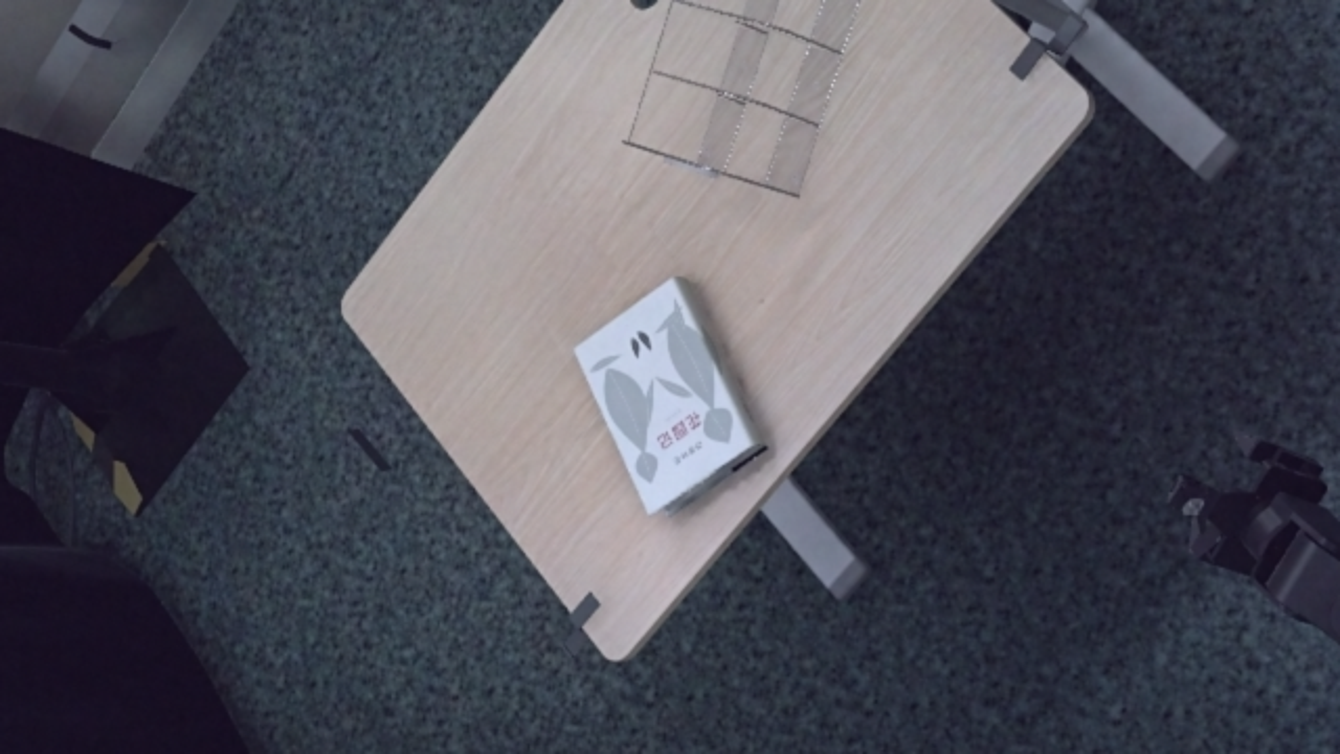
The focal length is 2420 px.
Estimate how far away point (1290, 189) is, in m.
2.92
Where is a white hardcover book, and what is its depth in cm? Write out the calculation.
Position in the image: (681, 447)
Edge pixels: (626, 310), (711, 487)
Span in the image = sqrt((711 - 626)**2 + (487 - 310)**2) = 196 px
Real span ~ 21.5 cm
Distance from the camera = focal length * real span / span in the image = 2420 * 21.5 / 196 = 265.5 cm
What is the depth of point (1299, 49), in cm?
293.4
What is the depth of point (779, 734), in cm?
324.5
